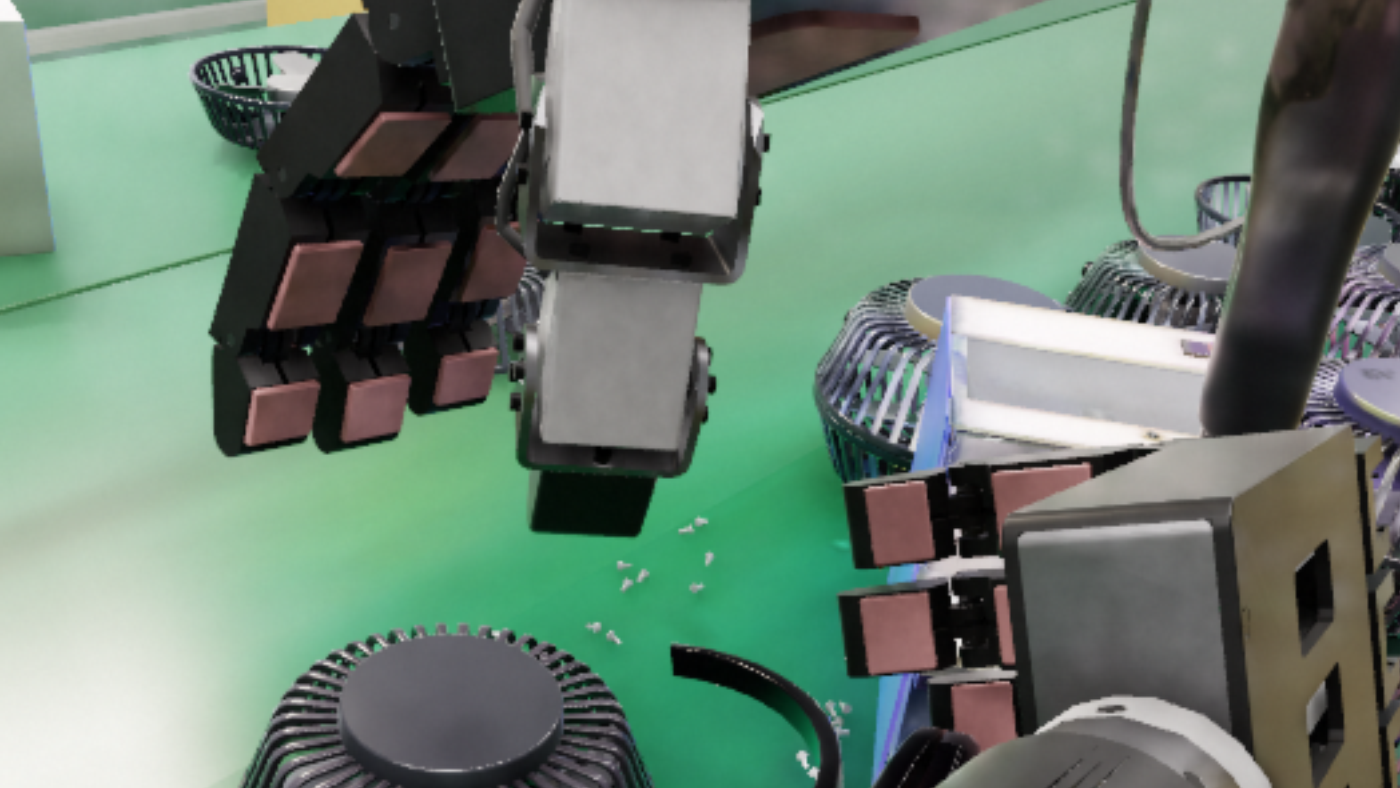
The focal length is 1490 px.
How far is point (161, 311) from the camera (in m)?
0.835
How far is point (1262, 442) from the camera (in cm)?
32.2
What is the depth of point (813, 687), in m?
0.603
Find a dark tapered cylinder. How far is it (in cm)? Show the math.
Position in the image: (1337, 25)
Edge pixels: (1255, 134), (1388, 167)
Size in the image = √((1388 - 1255)² + (167 - 134)²) = 137 px
Physical size ≈ 3.6 cm
Depth = focal length · physical size / size in the image = 1490 · 3.6 / 137 = 39.2 cm
